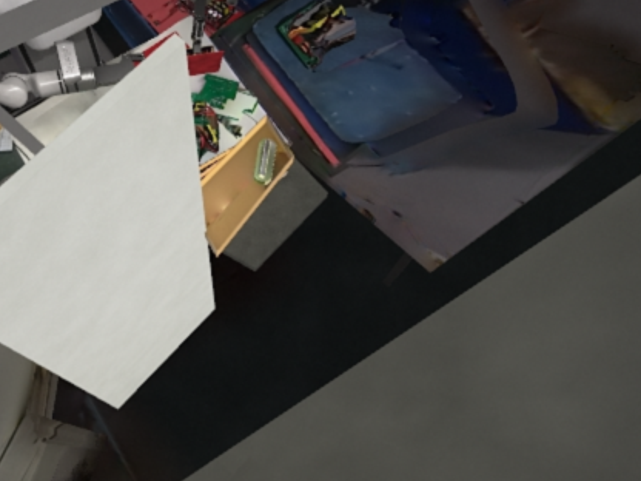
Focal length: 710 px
the surface at <446, 79> distance from viewpoint ... 6.9 ft.
depth order the green circuit board seen at <316, 36> vs the red circuit board seen at <202, 59> - farther ... The green circuit board.
the surface at <174, 28> camera depth ... 6.7 ft.
